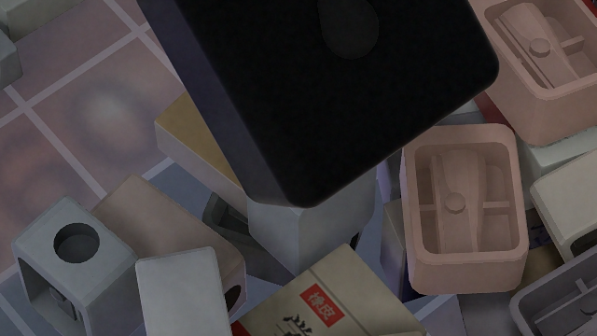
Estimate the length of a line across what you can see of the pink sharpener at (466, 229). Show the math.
Real size ≈ 3.0 cm
Opposite edges: (456, 125), (472, 292)
Size in the image = √((472 − 456)² + (292 − 125)²) = 168 px
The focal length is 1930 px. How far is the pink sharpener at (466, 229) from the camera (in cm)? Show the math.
Depth = focal length × real size ÷ size in the image = 1930 × 3.0 ÷ 168 = 34.5 cm
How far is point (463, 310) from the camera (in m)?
0.361
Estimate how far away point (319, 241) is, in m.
0.353
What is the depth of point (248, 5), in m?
0.283
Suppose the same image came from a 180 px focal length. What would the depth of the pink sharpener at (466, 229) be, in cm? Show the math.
Depth = focal length × real size ÷ size in the image = 180 × 3.0 ÷ 168 = 3.2 cm
